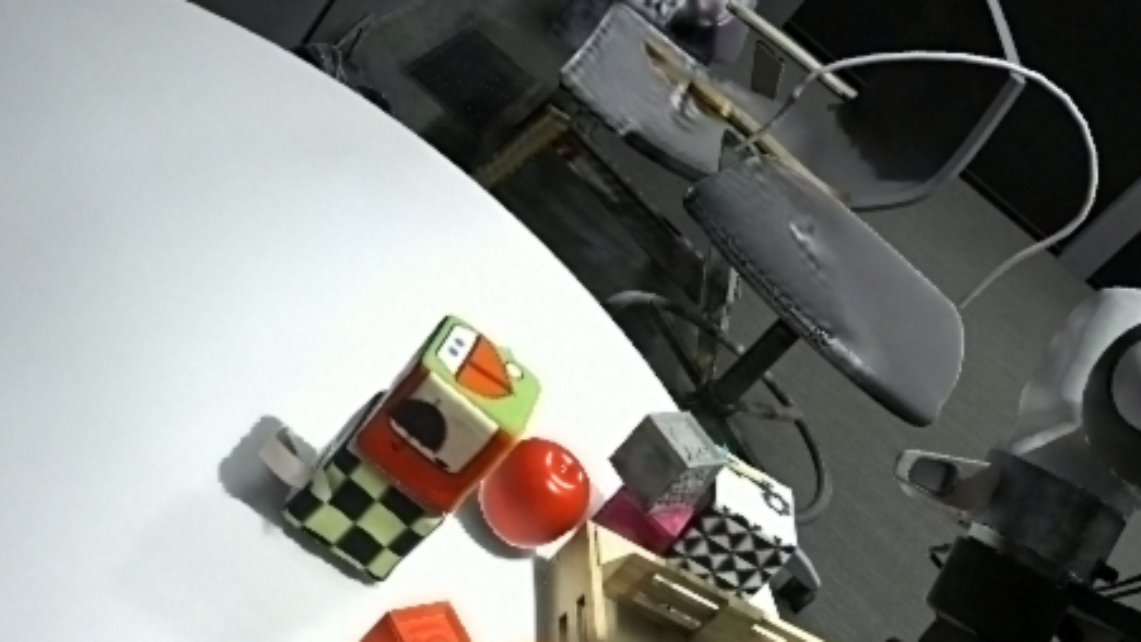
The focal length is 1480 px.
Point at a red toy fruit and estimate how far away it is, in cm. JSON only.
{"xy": [540, 511], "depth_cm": 102.9}
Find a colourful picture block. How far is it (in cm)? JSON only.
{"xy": [418, 418], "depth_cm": 88.9}
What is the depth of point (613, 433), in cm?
127.4
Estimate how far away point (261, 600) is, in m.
0.89
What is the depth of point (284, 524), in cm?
94.6
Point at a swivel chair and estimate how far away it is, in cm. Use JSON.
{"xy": [917, 362], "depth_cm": 222.5}
